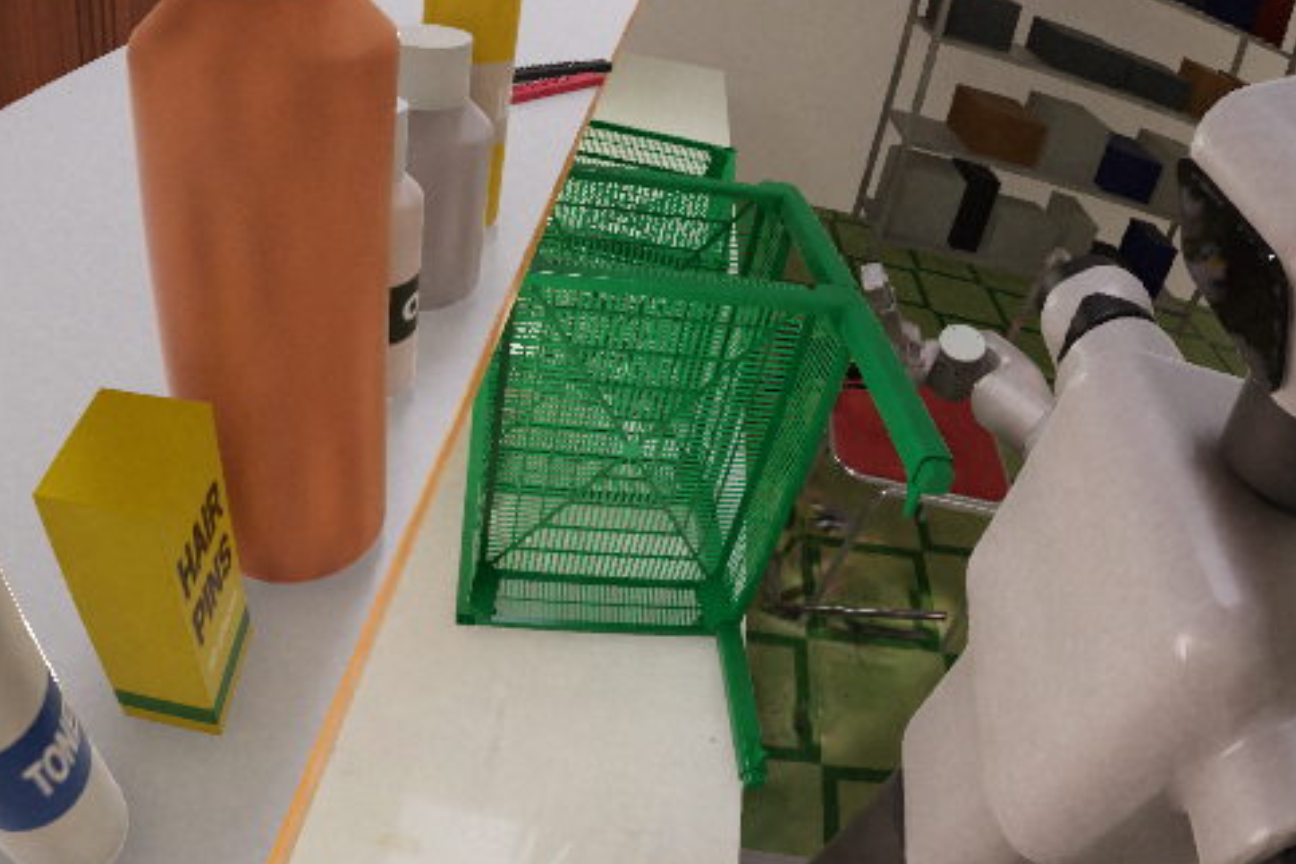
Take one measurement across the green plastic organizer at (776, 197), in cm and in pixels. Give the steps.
Actual size ≈ 46.0 cm
Opposite edges: (563, 629), (742, 182)
Size in the image = √((742 − 563)² + (629 − 182)²) = 482 px
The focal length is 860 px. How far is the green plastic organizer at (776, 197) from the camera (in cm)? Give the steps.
Distance = focal length × actual size ÷ size in the image = 860 × 46.0 ÷ 482 = 82.1 cm
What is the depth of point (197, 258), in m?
0.14
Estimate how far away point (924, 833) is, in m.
0.49
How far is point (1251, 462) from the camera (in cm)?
31.7
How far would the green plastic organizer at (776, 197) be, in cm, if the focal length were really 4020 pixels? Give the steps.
Distance = focal length × actual size ÷ size in the image = 4020 × 46.0 ÷ 482 = 383.7 cm
